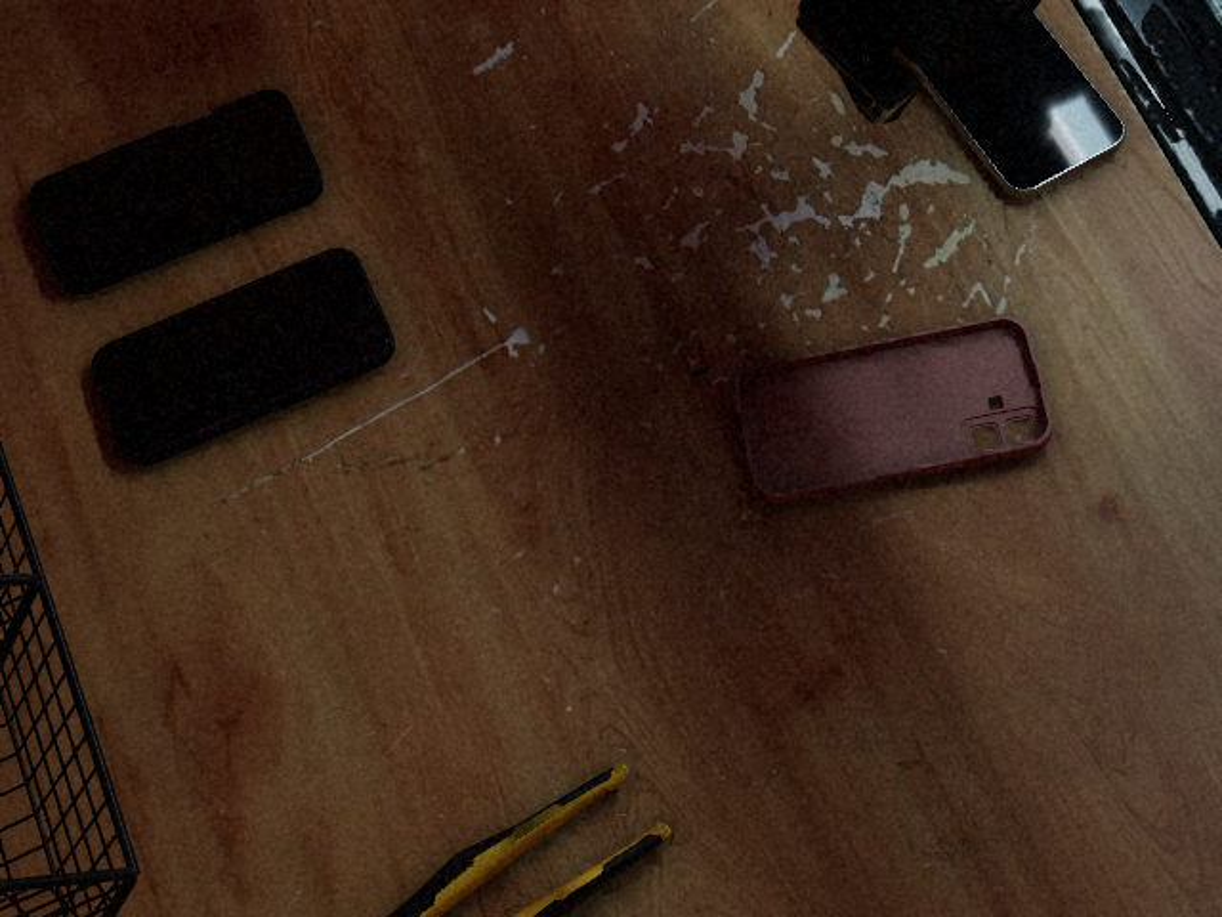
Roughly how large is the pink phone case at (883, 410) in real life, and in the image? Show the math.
Actual size ≈ 15.1 cm
Endpoints: (743, 439), (1042, 379)
Size in the image = √((1042 - 743)² + (439 - 379)²) = 305 px
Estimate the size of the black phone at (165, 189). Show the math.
Actual size ≈ 14.5 cm
Endpoints: (46, 238), (299, 136)
Size in the image = √((299 - 46)² + (238 - 136)²) = 273 px
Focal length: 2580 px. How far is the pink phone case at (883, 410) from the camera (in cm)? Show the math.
Distance = focal length · actual size / size in the image = 2580 · 15.1 / 305 = 127.7 cm
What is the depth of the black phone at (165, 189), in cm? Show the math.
Distance = focal length · actual size / size in the image = 2580 · 14.5 / 273 = 137.0 cm
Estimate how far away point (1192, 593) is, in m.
1.23
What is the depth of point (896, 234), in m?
1.33
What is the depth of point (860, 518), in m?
1.27
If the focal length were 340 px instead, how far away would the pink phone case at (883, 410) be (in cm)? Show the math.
Distance = focal length · actual size / size in the image = 340 · 15.1 / 305 = 16.8 cm
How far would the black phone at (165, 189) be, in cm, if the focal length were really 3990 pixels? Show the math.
Distance = focal length · actual size / size in the image = 3990 · 14.5 / 273 = 211.9 cm
